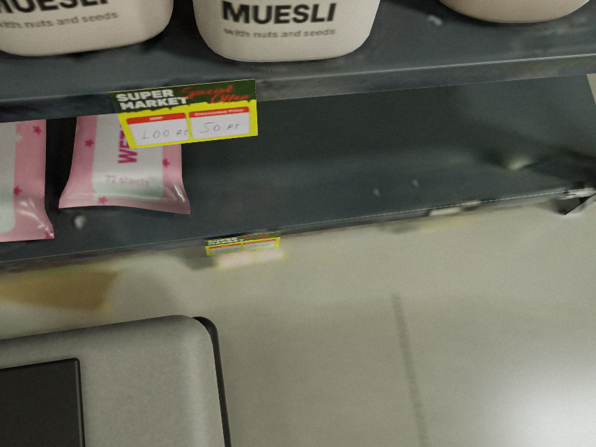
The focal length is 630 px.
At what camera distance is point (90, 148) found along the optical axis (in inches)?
31.71

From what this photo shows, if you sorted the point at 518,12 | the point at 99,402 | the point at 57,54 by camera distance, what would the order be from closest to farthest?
the point at 57,54 < the point at 518,12 < the point at 99,402

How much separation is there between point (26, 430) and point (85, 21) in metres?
0.43

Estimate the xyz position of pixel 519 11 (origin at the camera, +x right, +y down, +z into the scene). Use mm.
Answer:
(170, -162, 479)

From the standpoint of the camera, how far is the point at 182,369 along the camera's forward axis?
685 millimetres

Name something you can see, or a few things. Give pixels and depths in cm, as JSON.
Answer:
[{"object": "price card", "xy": [157, 120], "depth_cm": 48.3}]

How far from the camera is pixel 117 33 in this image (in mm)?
440

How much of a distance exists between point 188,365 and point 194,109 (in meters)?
0.32

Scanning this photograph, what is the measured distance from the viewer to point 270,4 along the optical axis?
401 millimetres

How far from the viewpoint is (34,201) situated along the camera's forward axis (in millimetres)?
785

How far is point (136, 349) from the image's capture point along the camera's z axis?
2.256 feet

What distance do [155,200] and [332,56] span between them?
40.6 centimetres

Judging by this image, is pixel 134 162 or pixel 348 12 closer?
pixel 348 12

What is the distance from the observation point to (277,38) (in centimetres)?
43.5

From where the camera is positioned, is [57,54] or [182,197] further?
[182,197]

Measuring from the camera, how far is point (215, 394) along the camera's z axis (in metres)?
0.71

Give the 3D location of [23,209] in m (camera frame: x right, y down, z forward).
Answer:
(-0.329, -0.016, 0.776)
